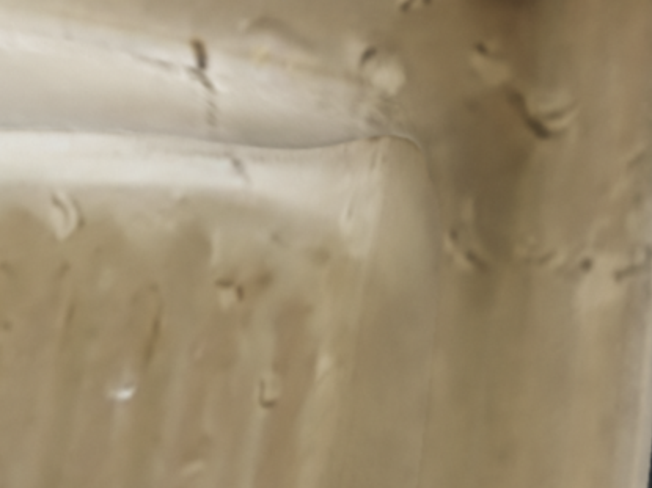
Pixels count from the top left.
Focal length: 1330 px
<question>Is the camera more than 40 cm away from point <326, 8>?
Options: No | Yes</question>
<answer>No</answer>
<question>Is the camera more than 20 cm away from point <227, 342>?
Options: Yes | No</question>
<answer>Yes</answer>
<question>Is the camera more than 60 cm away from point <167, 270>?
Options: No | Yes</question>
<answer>No</answer>
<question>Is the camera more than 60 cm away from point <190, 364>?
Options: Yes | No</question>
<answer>No</answer>
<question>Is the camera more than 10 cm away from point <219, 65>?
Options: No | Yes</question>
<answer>Yes</answer>
